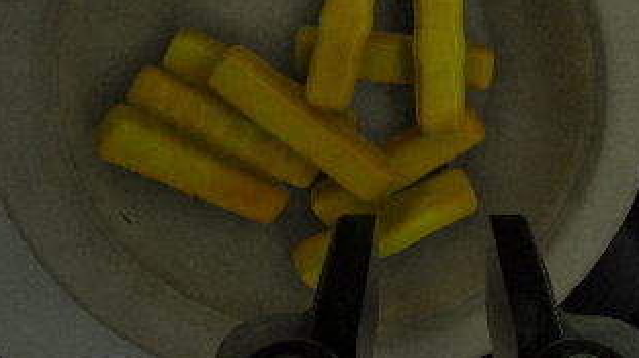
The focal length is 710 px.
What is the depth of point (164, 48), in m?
0.19
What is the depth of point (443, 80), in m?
0.18
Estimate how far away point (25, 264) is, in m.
0.21
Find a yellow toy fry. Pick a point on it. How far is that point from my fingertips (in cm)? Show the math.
Where the fingertips would meet: pixel (429, 264), depth ~ 12.8 cm
Yellow toy fry: pixel (205, 168), depth ~ 18.1 cm
Ahead = object depth - fingertip depth = 18.1 - 12.8 = 5.3 cm
Right of the fingertips ~ -5.6 cm
Down from the fingertips ~ -1.2 cm
Total distance = sqrt(ahead**2 + right**2 + down**2) = sqrt(5.3**2 + (-5.6)**2 + (-1.2)**2) = 7.8 cm
